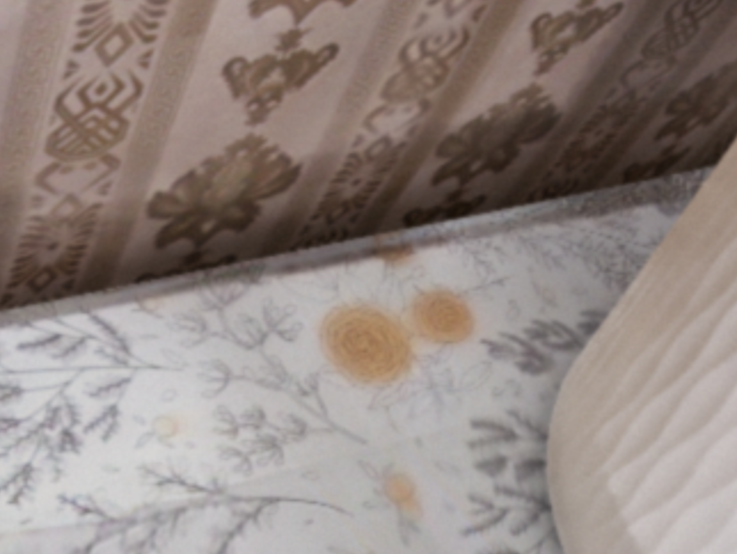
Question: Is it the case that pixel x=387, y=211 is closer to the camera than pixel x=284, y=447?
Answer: No.

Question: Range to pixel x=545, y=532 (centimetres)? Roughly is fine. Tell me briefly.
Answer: I'd estimate 59 cm.

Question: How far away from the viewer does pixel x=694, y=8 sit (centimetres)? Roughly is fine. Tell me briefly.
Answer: Around 66 cm.

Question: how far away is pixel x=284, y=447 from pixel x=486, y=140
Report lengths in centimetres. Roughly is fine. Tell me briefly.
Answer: That's roughly 19 cm.

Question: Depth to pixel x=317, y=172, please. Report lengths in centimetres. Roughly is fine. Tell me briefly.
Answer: I'd estimate 63 cm.

